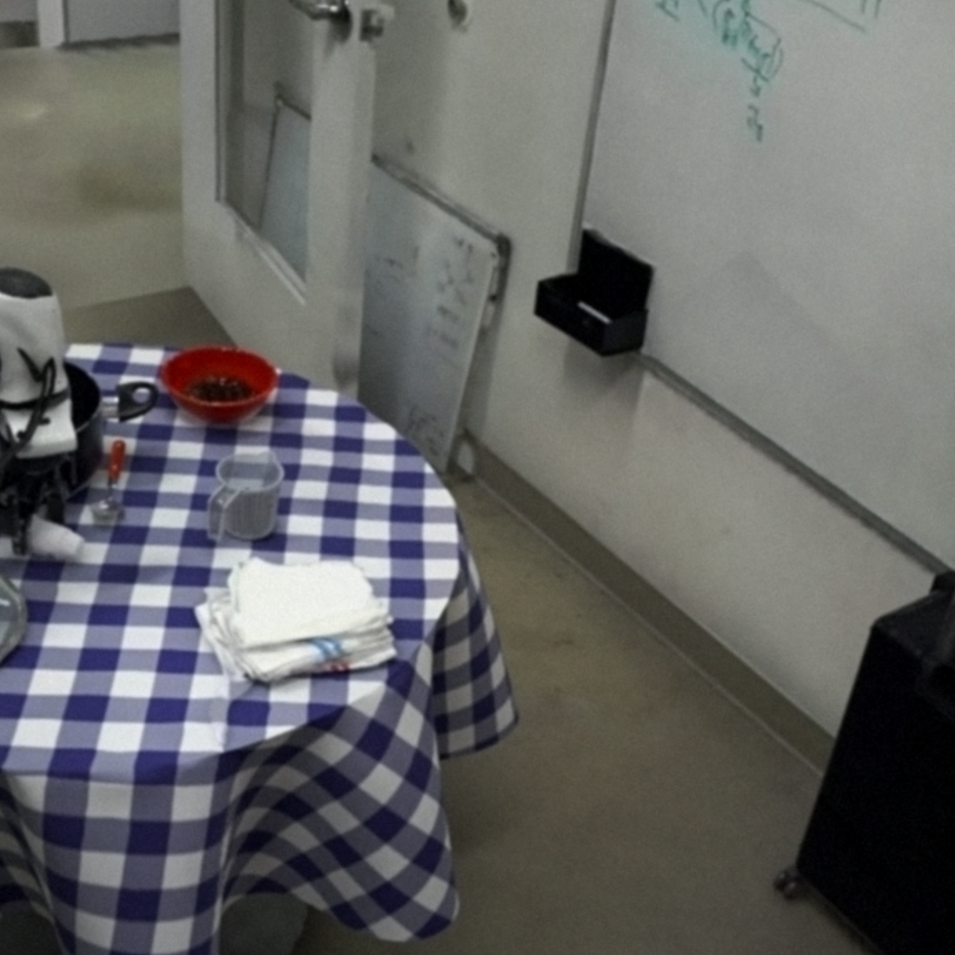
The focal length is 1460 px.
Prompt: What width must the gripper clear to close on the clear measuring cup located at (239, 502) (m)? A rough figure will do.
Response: 0.1 m

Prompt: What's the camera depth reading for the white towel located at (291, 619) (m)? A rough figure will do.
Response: 1.7 m

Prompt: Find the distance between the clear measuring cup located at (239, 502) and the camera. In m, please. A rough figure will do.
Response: 1.8 m

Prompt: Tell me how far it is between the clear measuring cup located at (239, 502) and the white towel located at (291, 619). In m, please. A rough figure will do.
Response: 0.2 m

